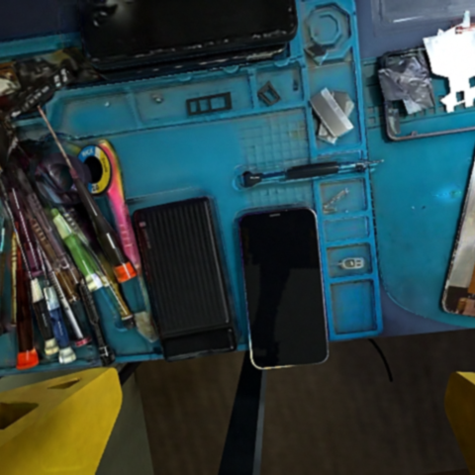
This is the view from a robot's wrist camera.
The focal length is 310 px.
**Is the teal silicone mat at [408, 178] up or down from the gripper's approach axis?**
To aim directly at the teal silicone mat at [408, 178], the end effector must shift, in its own frame, up.

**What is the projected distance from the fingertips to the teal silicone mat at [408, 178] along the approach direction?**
That'd be 0.203 m.

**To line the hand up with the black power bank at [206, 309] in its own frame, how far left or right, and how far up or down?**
The sideways and vertical offset from the gripper's axis to the black power bank at [206, 309] is 0.059 m to the left and 0.078 m down.

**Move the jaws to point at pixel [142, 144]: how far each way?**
0.119 m to the left and 0.048 m up should do it.

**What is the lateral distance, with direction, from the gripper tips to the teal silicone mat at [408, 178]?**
It's 0.112 m to the right.

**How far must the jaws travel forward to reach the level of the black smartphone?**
Looks like 0.167 m.

